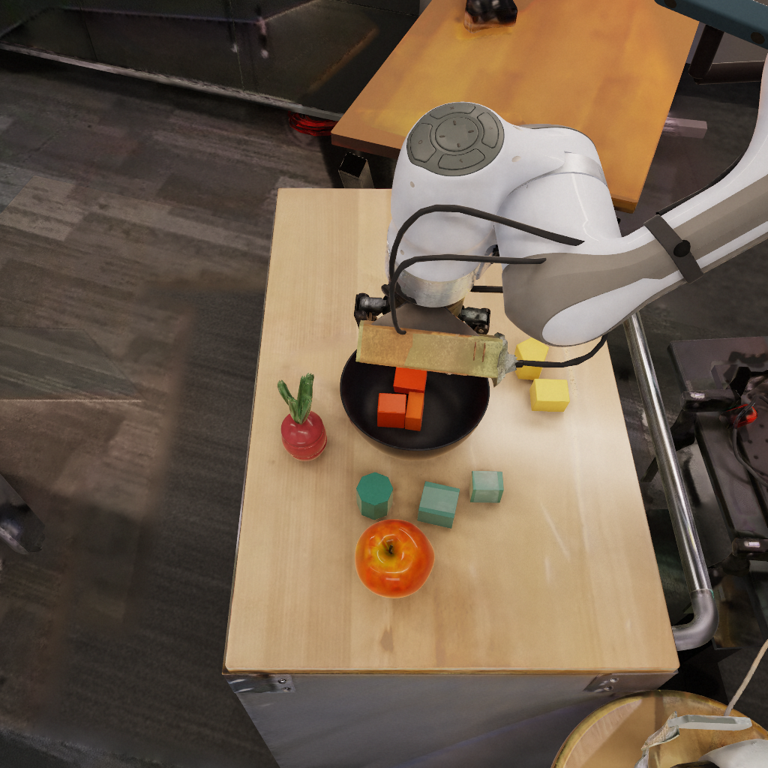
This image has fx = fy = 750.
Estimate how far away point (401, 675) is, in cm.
76.6
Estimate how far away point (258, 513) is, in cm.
83.7
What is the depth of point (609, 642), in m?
0.76
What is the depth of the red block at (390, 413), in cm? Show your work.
Real span ≈ 4.1 cm
Endpoints: (390, 427), (392, 393)
Span in the image = √((392 - 390)² + (427 - 393)²) = 34 px
Depth = focal length × real span / span in the image = 750 × 4.1 / 34 = 90.4 cm
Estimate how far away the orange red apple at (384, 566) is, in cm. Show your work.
Real span ≈ 7.6 cm
Endpoints: (365, 586), (421, 530)
Span in the image = √((421 - 365)² + (586 - 530)²) = 79 px
Depth = focal length × real span / span in the image = 750 × 7.6 / 79 = 72.2 cm
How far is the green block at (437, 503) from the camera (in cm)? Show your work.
Real span ≈ 4.4 cm
Endpoints: (433, 524), (442, 485)
Span in the image = √((442 - 433)² + (524 - 485)²) = 40 px
Depth = focal length × real span / span in the image = 750 × 4.4 / 40 = 82.5 cm
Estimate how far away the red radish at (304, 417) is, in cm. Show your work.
Real span ≈ 4.1 cm
Endpoints: (282, 422), (317, 415)
Span in the image = √((317 - 282)² + (422 - 415)²) = 36 px
Depth = focal length × real span / span in the image = 750 × 4.1 / 36 = 85.4 cm
